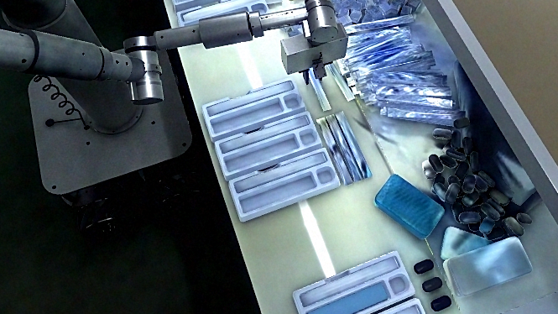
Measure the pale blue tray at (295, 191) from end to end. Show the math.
Physical span ≈ 23.8 cm
Endpoints: (234, 202), (332, 165)
Apparent span = √((332 - 234)² + (202 - 165)²) = 105 px
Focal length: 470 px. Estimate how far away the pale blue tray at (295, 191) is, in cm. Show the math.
Distance = focal length · physical span / apparent span = 470 · 23.8 / 105 = 106.5 cm
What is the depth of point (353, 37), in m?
1.258
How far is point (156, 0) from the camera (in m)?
2.228
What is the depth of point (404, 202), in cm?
104.7
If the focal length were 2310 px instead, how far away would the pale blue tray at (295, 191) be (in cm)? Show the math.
Distance = focal length · physical span / apparent span = 2310 · 23.8 / 105 = 523.6 cm
